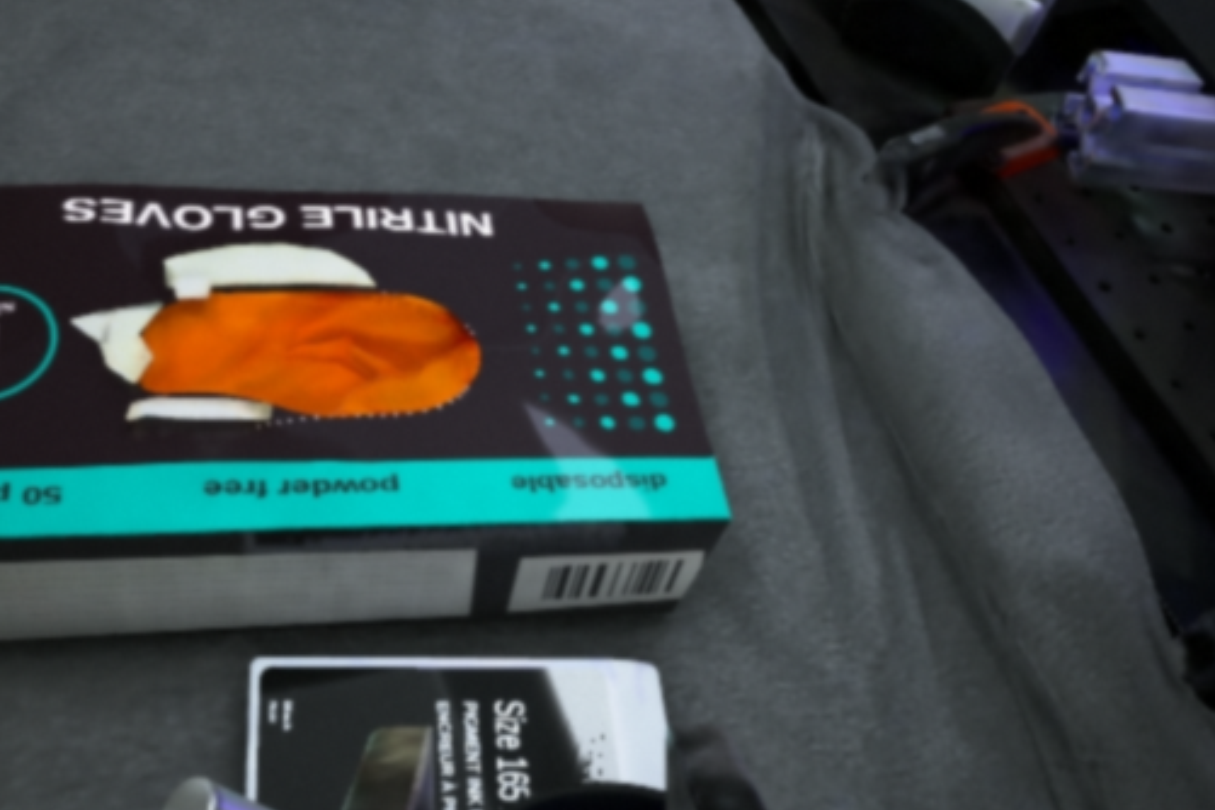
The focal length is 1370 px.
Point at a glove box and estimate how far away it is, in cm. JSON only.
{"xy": [246, 381], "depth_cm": 39.4}
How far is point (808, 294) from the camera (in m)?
0.54
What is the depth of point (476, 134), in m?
0.56
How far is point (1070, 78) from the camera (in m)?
0.66
